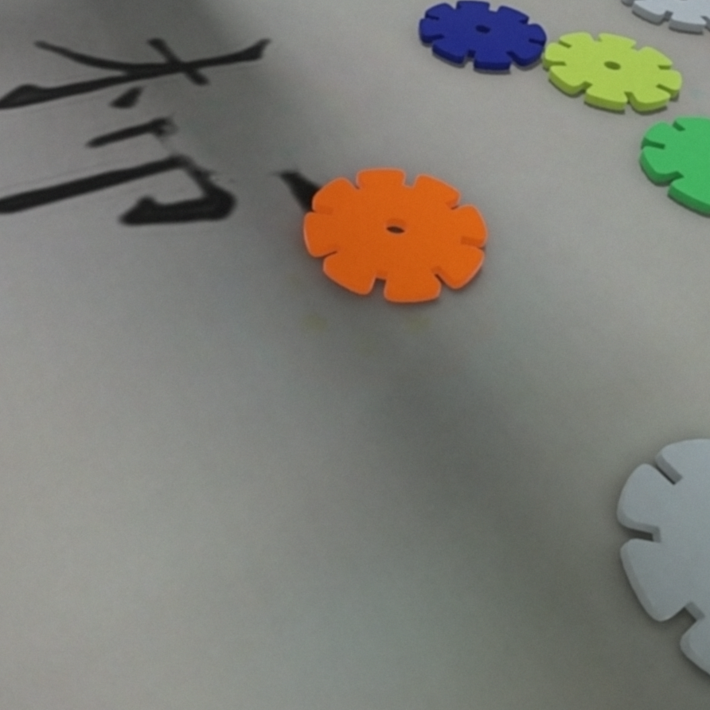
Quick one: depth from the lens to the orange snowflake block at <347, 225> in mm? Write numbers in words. one hundred fifteen millimetres
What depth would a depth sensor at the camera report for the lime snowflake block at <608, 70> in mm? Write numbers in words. one hundred fifty-six millimetres
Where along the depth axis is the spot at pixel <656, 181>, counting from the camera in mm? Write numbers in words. one hundred thirty-three millimetres
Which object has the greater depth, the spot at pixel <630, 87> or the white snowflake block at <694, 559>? the spot at pixel <630, 87>
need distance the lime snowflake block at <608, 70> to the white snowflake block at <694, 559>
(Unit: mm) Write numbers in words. one hundred twenty-two millimetres
